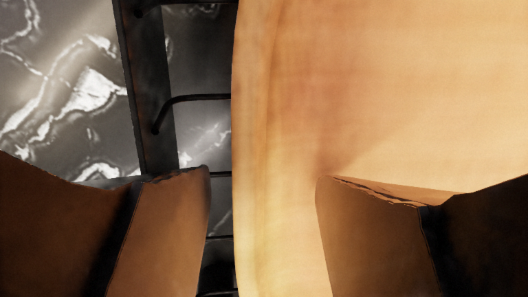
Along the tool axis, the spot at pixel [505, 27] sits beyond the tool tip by 19 millimetres.
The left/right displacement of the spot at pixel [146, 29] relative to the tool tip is 29 millimetres to the left.
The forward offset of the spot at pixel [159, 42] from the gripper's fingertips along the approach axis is 25 millimetres.
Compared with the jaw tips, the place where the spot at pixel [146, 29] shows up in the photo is higher.
